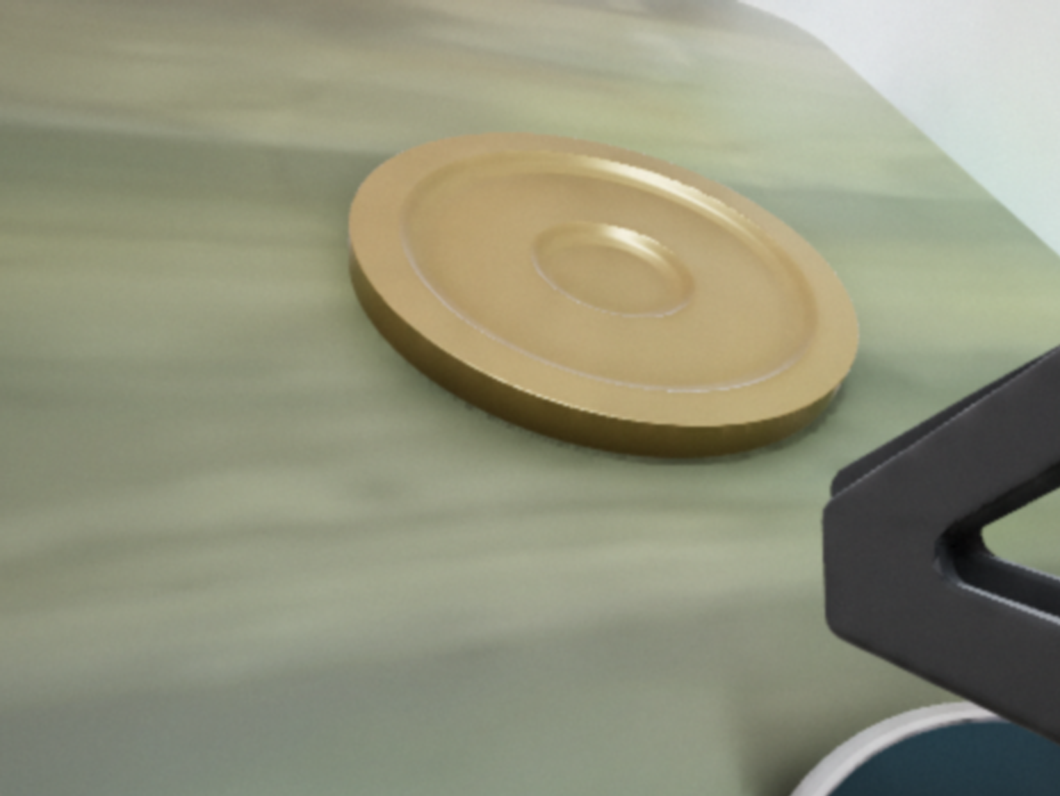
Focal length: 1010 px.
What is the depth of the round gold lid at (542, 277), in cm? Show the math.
True span ≈ 10.5 cm
Edges: (349, 213), (845, 378)
Span in pixels = sqrt((845 - 349)^2 + (378 - 213)^2) = 523 px
Distance from the camera = focal length * true span / span in pixels = 1010 * 10.5 / 523 = 20.3 cm
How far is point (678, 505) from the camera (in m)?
0.176
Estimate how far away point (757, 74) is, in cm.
36.5
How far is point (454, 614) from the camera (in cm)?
14.5
